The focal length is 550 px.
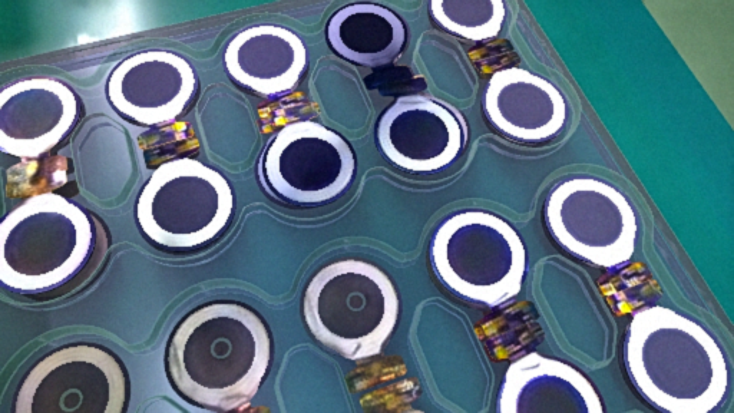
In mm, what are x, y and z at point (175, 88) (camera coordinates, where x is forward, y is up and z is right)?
(268, 57, -92)

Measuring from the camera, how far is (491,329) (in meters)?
0.227

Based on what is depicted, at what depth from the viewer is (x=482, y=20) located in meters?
0.299

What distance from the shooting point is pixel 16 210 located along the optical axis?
23.6 centimetres

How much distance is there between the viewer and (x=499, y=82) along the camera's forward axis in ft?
0.922

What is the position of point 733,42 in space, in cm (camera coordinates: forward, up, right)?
(136.9, 40.5, 90.4)

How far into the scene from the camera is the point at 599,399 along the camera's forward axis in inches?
8.51

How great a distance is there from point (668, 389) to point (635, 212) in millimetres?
77

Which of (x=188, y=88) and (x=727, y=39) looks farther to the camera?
(x=727, y=39)

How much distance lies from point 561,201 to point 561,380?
0.080 meters

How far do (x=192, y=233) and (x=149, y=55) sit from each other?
0.101 m

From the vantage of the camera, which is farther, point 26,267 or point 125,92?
point 125,92

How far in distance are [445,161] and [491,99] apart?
0.044 metres

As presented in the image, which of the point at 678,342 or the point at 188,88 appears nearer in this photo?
the point at 678,342

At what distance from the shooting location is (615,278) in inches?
9.45

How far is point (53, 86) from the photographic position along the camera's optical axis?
26.4cm

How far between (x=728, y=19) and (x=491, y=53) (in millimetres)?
1454

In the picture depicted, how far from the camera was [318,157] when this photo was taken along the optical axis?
256mm

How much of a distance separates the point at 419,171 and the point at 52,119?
6.73 inches

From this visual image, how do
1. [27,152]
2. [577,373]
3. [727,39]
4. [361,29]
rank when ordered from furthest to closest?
[727,39] > [361,29] > [27,152] > [577,373]

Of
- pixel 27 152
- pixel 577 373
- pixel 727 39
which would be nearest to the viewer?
pixel 577 373

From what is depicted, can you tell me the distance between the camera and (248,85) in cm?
27.1

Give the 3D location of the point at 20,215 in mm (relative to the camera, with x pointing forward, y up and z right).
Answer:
(235, -4, -146)
